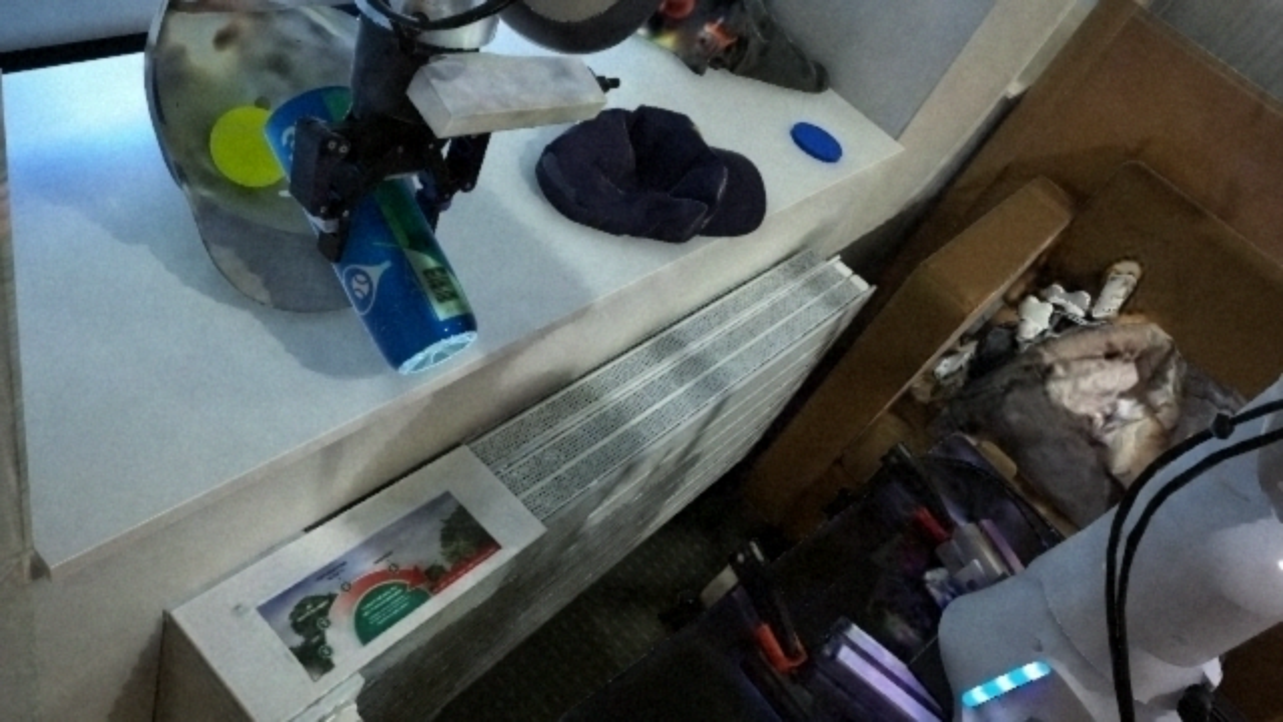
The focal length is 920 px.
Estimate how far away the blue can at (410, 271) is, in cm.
63.7
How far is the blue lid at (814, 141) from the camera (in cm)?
127.1
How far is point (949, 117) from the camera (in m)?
1.566
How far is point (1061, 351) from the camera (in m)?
1.516
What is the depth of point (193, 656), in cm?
69.7
